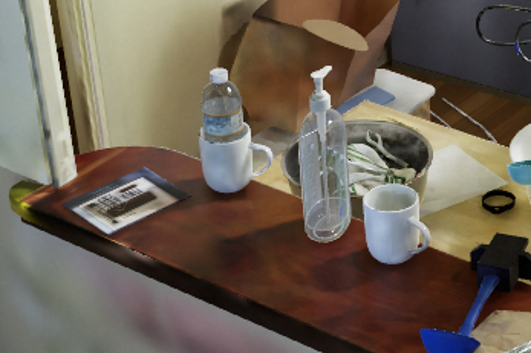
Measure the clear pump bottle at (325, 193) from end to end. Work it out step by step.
Physical span: about 20.6 cm
Opposite edges: (320, 111), (328, 241)
Span in pixels = sqrt((328 - 320)^2 + (241 - 111)^2) = 130 px
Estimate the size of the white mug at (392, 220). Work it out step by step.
Physical span: about 11.9 cm
Opposite edges: (384, 184), (403, 261)
Span in pixels = sqrt((403 - 384)^2 + (261 - 184)^2) = 79 px
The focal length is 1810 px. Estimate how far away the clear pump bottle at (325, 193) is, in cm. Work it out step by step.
Distance = focal length * physical span / span in pixels = 1810 * 20.6 / 130 = 286.8 cm
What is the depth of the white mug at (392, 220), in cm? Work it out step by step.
Distance = focal length * physical span / span in pixels = 1810 * 11.9 / 79 = 272.6 cm
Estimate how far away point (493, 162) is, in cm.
327.7
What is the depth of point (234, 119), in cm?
285.8
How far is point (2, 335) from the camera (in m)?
3.254
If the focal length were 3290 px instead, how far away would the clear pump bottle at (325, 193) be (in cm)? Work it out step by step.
Distance = focal length * physical span / span in pixels = 3290 * 20.6 / 130 = 521.3 cm
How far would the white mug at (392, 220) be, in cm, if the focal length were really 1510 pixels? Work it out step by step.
Distance = focal length * physical span / span in pixels = 1510 * 11.9 / 79 = 227.5 cm
